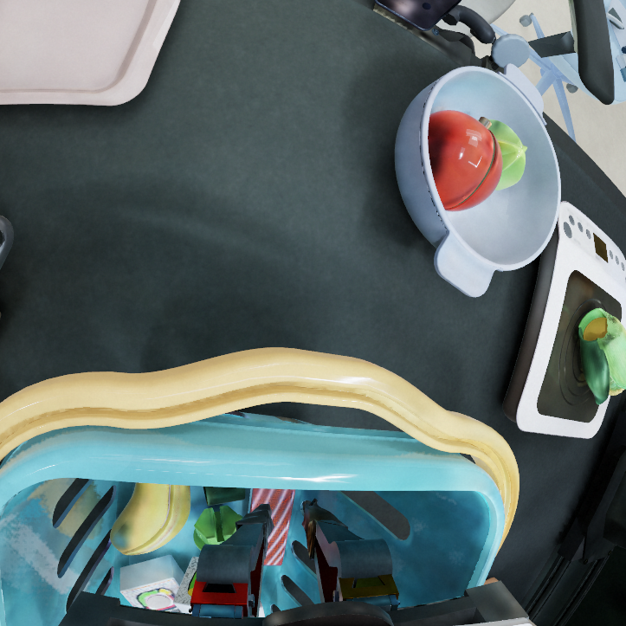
Robot, how far are your fingertips from pixel (x=583, y=350)?
=> ~9.5 inches.
how much distance between gripper fingers and pixel (x=370, y=237)
=> ~6.4 inches.
Pixel (x=168, y=364): how far in front of the fingers, along the direction the hand points?
=> ~0.3 inches.
